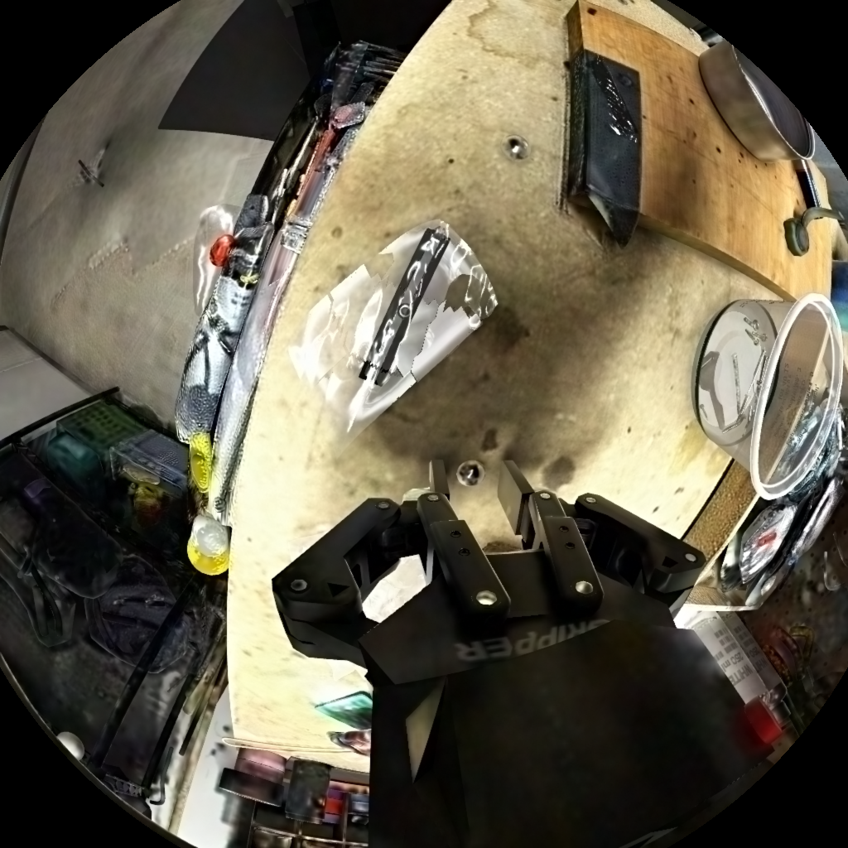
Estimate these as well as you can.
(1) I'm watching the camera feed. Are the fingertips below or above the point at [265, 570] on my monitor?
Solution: The fingertips appear above the point at [265, 570] in the image.
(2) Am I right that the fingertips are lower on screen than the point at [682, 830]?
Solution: No.
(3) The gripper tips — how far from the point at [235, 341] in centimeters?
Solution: It's 24.9 centimetres.
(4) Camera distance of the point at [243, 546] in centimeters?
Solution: The point at [243, 546] sits about 19.2 centimetres away.
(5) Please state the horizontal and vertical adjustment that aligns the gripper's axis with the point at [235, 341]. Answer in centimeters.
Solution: The gripper should go 19.7 centimetres left and 7.0 centimetres up.
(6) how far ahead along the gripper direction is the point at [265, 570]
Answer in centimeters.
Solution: 0.8 centimetres from the fingertips.
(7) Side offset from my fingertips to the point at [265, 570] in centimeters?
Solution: 13.3 centimetres left, approximately.
